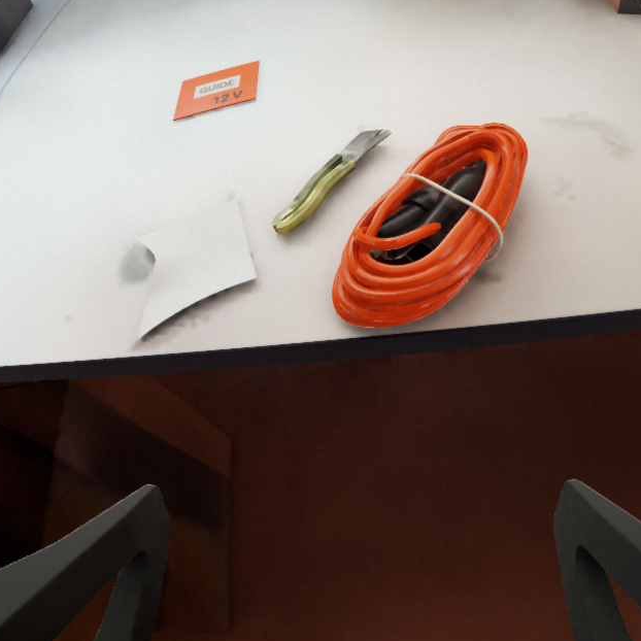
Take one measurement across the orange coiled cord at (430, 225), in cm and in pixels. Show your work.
Actual span ≈ 6.5 cm
Endpoints: (390, 187), (476, 269)
Span in the image = √((476 − 390)² + (269 − 187)²) = 119 px
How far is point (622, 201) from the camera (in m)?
0.31
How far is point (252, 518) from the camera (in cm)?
96.4
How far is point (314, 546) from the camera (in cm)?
92.9
